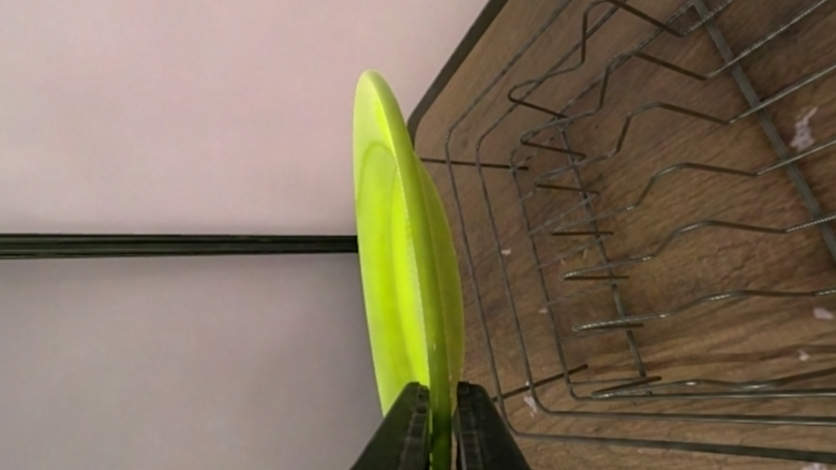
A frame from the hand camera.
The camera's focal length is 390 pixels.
Alignment to the grey wire dish rack at pixel (x=811, y=457), two components please: lateral and vertical.
A. 12 centimeters to the right and 4 centimeters down
B. 12 centimeters to the right and 4 centimeters up
C. 12 centimeters to the left and 4 centimeters down
D. 12 centimeters to the left and 4 centimeters up
Answer: A
Tell me how far into the scene the grey wire dish rack at pixel (x=811, y=457) sits, measured from the camera.
A. 13 centimeters
B. 24 centimeters
C. 7 centimeters
D. 46 centimeters
Answer: A
